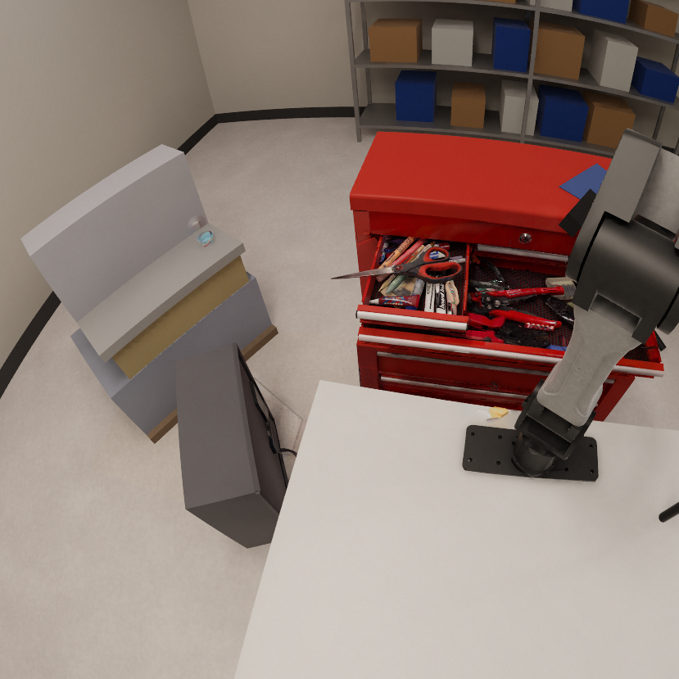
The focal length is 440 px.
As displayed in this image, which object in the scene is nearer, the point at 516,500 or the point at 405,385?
the point at 516,500

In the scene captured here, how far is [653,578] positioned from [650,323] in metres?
0.419

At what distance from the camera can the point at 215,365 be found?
1.238 metres

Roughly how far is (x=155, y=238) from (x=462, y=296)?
1252mm

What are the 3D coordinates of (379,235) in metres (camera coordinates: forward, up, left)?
(0.782, 0.191, -0.073)

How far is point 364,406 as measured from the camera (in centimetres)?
64.1

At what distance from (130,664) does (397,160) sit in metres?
1.723

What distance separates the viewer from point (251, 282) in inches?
66.88

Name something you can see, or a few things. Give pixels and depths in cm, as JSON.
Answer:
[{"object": "closed red drawer", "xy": [491, 391], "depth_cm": 94.5}, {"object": "red handled wire stripper", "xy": [496, 309], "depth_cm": 70.2}]

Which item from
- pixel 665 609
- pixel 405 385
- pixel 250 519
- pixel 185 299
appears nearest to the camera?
pixel 665 609

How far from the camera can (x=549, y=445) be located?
0.480m

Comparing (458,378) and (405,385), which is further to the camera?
(405,385)

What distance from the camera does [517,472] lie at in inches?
21.17

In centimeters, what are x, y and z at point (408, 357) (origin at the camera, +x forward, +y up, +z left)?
(88.8, -3.7, -14.2)

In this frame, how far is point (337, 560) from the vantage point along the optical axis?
1.652ft

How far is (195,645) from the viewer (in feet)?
3.772

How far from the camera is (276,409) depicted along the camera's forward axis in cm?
169.9

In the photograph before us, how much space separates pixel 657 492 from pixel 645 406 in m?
1.275
